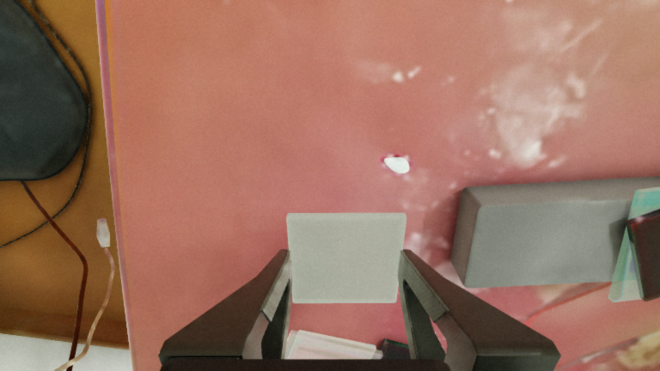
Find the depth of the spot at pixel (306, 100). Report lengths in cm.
16.7 centimetres
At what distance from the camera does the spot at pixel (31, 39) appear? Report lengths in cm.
65.6 centimetres
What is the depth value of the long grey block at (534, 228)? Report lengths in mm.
171 millimetres
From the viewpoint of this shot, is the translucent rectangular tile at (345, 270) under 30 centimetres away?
Yes
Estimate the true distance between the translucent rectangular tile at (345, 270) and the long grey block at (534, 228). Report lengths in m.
0.098 metres
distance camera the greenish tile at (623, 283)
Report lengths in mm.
182 millimetres
